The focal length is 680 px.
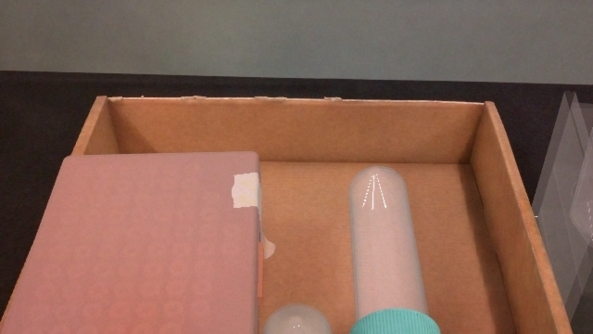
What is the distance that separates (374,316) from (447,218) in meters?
0.101

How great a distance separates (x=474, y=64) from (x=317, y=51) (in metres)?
0.171

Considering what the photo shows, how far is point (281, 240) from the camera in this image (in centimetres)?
32.6

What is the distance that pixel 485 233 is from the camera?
0.328m

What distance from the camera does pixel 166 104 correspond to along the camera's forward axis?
0.349 m

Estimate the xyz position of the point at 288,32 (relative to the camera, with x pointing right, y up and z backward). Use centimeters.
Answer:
(-0.8, 14.3, -72.7)

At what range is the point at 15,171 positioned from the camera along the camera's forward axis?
367 mm

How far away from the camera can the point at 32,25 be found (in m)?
0.740

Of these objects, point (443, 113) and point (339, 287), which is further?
point (443, 113)

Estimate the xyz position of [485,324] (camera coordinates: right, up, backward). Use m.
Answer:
(0.080, -0.066, -0.288)

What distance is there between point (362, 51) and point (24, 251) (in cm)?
48.9

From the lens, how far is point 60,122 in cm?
39.9

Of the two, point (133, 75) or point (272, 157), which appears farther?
point (133, 75)

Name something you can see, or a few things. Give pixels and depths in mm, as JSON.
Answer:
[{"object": "large test tube", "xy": [393, 261], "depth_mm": 274}]

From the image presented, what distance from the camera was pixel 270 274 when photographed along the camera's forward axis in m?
0.310

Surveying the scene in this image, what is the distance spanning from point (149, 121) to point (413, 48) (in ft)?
1.438

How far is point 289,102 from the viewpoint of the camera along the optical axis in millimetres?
347
